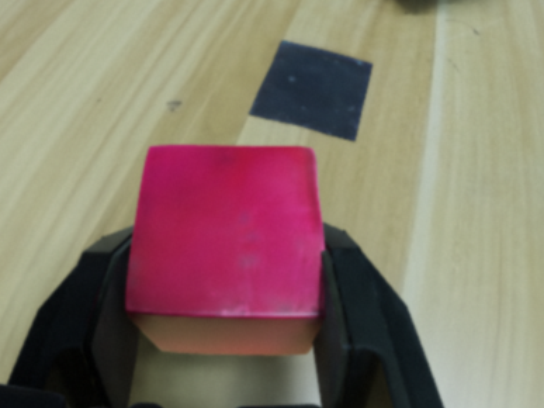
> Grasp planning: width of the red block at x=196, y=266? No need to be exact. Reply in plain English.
4 cm wide.
